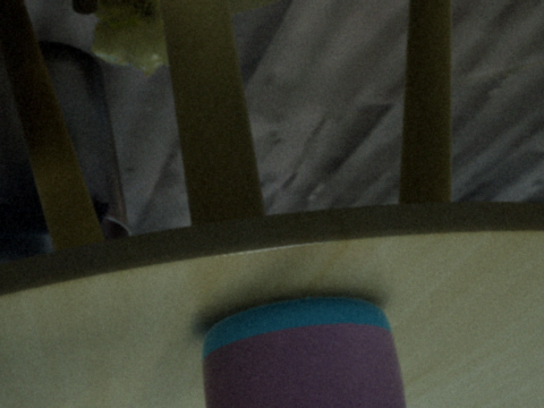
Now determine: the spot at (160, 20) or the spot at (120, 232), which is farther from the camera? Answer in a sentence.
Comparing the spot at (160, 20) with the spot at (120, 232), the object at greater depth is the spot at (120, 232).
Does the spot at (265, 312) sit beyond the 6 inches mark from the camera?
Yes.
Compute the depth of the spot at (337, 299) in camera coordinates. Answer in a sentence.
Measured from the camera, the spot at (337, 299) is 13.0 inches away.
